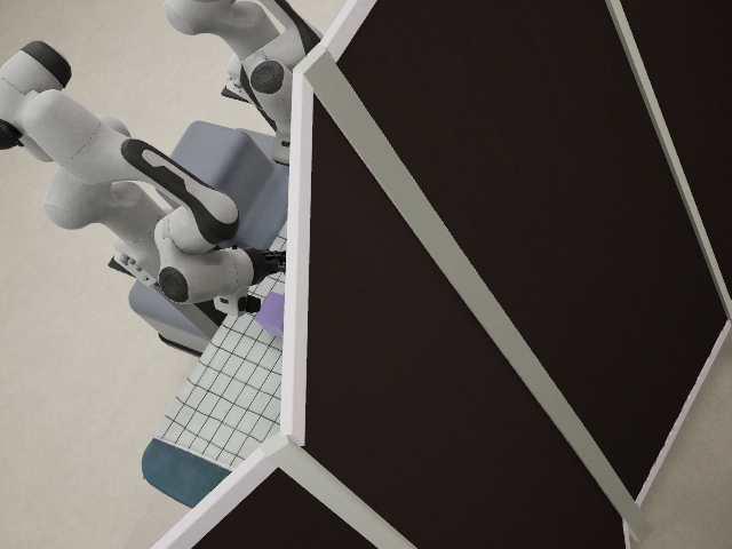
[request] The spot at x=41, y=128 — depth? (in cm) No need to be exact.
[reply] 223 cm from the camera.
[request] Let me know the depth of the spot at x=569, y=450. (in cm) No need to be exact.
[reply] It's roughly 241 cm from the lens.
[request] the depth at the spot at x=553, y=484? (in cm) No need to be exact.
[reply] I'd say 223 cm.
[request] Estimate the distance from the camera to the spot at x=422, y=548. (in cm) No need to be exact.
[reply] 155 cm from the camera.
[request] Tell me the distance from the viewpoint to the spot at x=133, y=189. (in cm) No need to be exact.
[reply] I'd say 269 cm.
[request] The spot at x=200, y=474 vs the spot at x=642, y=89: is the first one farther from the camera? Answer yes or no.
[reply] Yes
